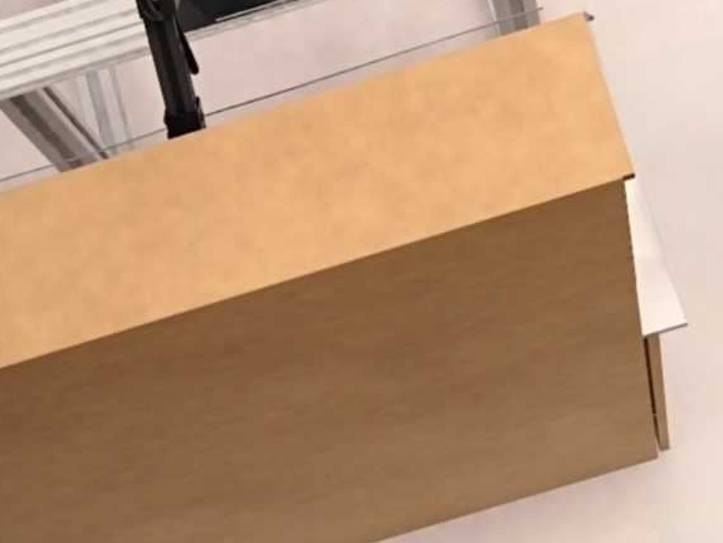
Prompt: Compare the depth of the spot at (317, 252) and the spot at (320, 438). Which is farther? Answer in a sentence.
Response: Between the spot at (320, 438) and the spot at (317, 252), the one that lies farther from the camera is the spot at (320, 438).

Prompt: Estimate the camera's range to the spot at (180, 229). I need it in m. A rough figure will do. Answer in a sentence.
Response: The spot at (180, 229) lies at roughly 1.3 m from the camera.

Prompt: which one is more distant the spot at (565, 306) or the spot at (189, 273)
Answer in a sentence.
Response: As for the spot at (565, 306) and the spot at (189, 273), the farther away is the spot at (565, 306).

